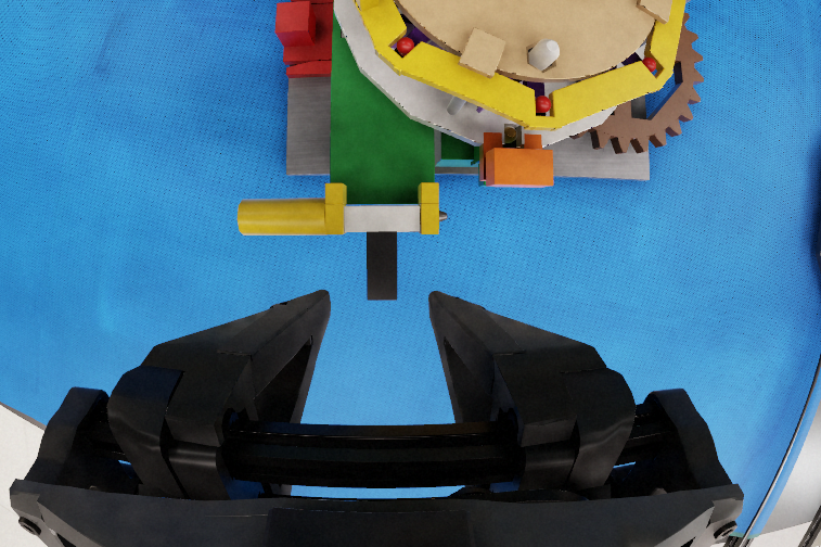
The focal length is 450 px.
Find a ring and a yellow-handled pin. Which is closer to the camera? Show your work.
Ring: pixel (662, 40), depth ~ 13.8 cm
Yellow-handled pin: pixel (298, 215), depth ~ 17.1 cm
Comparison: 13.8 < 17.1
Answer: ring
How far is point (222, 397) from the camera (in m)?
0.08
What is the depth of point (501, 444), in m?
0.08
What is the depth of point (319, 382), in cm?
25.6
